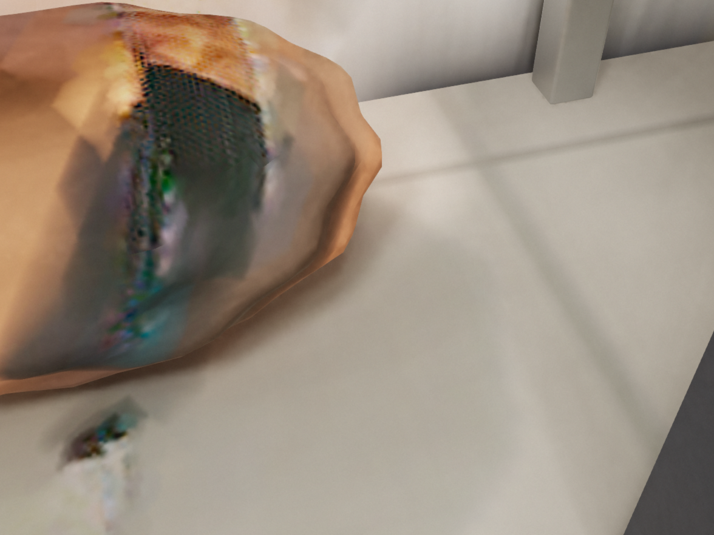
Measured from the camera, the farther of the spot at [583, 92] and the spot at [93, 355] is the spot at [583, 92].
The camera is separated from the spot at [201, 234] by 0.396 metres.
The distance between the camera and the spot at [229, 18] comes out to 0.491 metres.
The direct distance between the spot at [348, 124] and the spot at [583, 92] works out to 0.266 metres.
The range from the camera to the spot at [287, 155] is 0.424 metres.
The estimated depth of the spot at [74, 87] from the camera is 0.418 metres.
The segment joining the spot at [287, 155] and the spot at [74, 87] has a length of 0.112 metres.
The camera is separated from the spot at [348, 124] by 0.477 metres.
